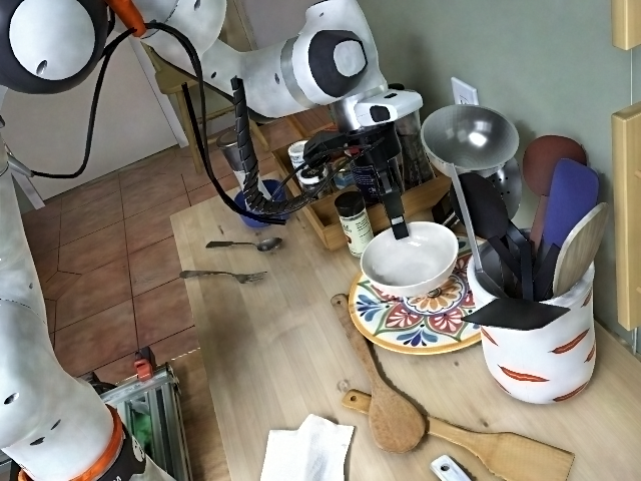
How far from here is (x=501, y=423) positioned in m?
0.794

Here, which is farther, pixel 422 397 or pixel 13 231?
pixel 422 397

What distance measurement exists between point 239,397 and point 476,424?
13.65 inches

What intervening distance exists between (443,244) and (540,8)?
0.371m

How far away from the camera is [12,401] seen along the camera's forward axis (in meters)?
0.573

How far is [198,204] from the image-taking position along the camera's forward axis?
1438mm

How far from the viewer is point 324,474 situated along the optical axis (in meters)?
0.803

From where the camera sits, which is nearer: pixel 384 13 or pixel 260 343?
pixel 260 343

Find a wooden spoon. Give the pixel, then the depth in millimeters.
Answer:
(402, 422), 822 millimeters

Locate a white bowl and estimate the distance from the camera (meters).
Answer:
[438, 251], 0.971 meters

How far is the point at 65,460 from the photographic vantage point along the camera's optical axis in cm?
70.7

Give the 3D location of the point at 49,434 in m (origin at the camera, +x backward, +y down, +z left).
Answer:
(-0.669, 0.201, 0.282)

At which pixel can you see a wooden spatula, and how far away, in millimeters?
(517, 462), 741 millimeters

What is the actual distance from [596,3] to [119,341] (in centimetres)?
237.6

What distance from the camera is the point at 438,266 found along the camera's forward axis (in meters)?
0.957

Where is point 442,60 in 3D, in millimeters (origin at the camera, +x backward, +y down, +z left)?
(-1021, -285, -193)

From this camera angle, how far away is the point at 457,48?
0.949 m

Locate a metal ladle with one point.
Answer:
[484, 131]

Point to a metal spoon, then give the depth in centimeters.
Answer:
(267,246), 123.2 centimeters

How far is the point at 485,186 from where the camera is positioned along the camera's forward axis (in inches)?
29.12

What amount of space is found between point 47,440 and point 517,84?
0.692 metres

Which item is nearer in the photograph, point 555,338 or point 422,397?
point 555,338
